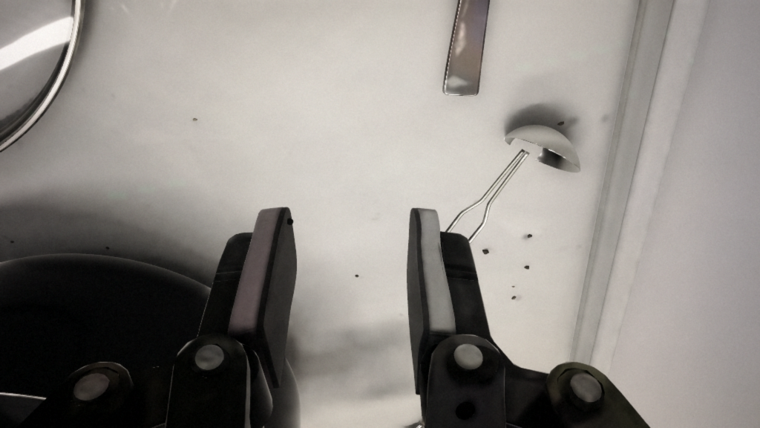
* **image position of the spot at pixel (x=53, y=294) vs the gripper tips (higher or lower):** Lower.
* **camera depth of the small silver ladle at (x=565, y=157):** 248 millimetres.
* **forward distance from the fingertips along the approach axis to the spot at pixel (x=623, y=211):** 111 millimetres.
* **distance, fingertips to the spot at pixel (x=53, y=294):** 201 millimetres.
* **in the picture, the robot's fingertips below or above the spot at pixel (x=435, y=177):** Below.
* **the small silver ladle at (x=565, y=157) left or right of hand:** Right.
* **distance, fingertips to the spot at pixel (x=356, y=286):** 206 millimetres.
